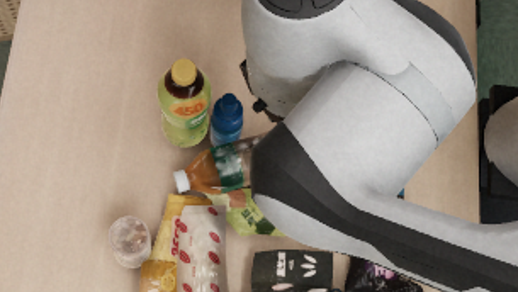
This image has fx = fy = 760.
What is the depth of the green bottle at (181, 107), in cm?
98.2
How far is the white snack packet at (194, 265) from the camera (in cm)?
101.3
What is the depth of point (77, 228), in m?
1.05
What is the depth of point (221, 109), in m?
0.99
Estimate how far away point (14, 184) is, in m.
1.07
